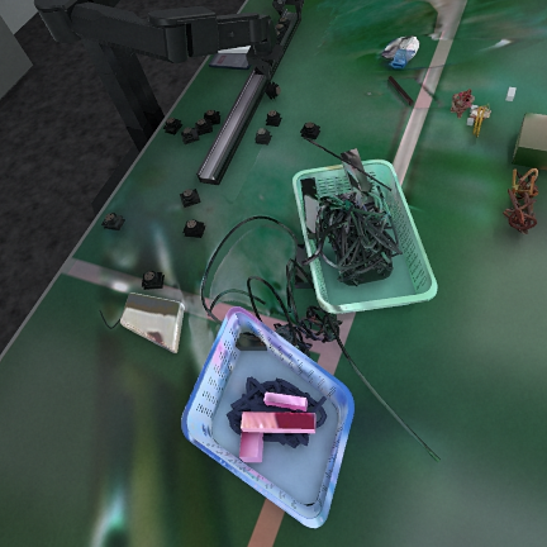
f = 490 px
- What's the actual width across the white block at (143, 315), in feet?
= 0.4
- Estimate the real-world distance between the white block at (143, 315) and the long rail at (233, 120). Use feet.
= 2.4
